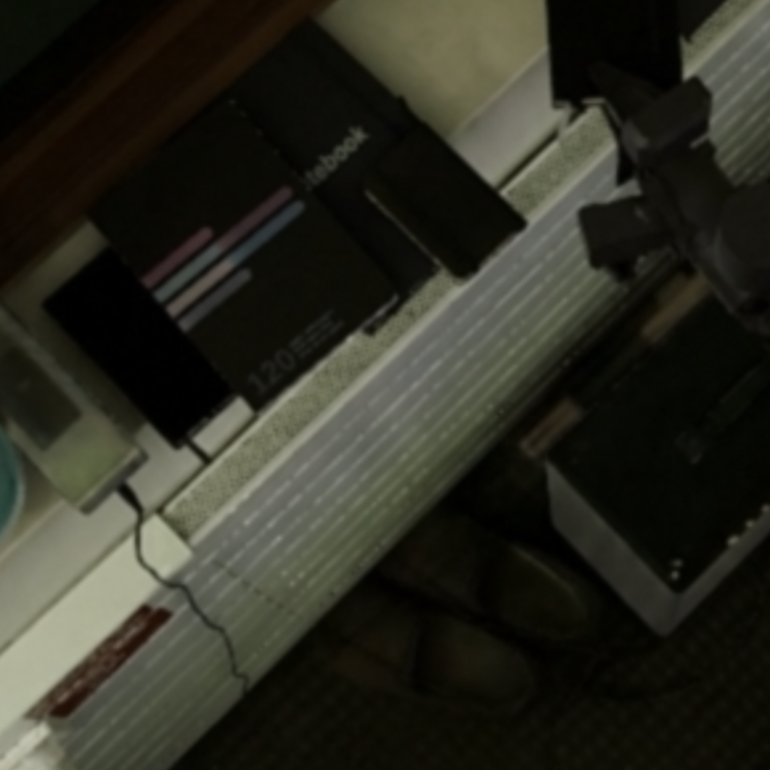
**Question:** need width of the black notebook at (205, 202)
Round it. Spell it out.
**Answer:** thirteen centimetres

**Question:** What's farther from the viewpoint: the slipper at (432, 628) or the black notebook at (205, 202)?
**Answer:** the slipper

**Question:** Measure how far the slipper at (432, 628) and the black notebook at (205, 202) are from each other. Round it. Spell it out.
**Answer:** one hundred eight centimetres

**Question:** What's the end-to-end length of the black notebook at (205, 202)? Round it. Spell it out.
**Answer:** twenty centimetres

